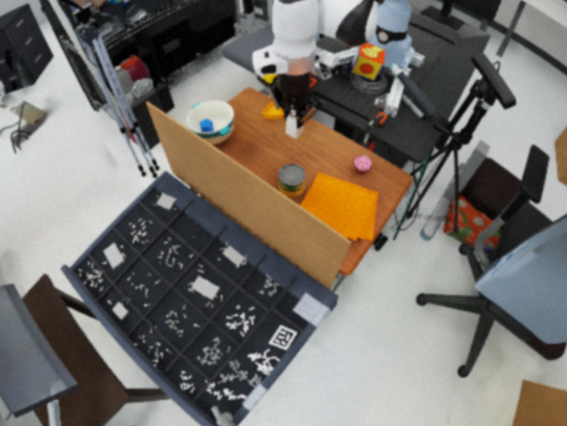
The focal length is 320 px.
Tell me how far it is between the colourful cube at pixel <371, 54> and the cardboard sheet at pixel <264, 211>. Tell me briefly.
The distance is about 24.9 inches.
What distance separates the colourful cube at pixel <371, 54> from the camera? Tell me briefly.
Around 36.0 inches.
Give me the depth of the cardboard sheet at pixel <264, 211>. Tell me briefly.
27.6 inches from the camera.
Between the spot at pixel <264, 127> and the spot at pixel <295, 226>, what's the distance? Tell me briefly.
Roughly 15.2 inches.
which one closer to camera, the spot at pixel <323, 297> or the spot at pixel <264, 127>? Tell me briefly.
That's the spot at pixel <323, 297>.
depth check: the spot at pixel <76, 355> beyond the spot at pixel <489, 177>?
No
